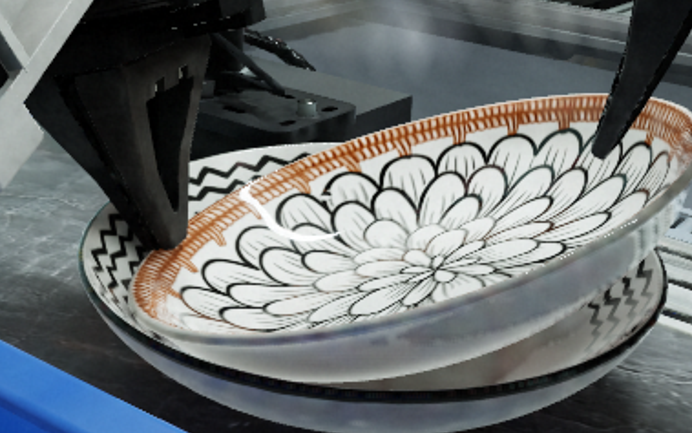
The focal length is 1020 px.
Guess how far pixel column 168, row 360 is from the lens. approximately 29.2 cm
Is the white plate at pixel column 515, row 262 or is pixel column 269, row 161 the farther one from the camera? pixel column 269, row 161
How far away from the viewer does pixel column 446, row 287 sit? approximately 35.4 cm
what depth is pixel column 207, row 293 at approximately 38.3 cm
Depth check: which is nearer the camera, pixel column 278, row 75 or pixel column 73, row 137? pixel column 73, row 137
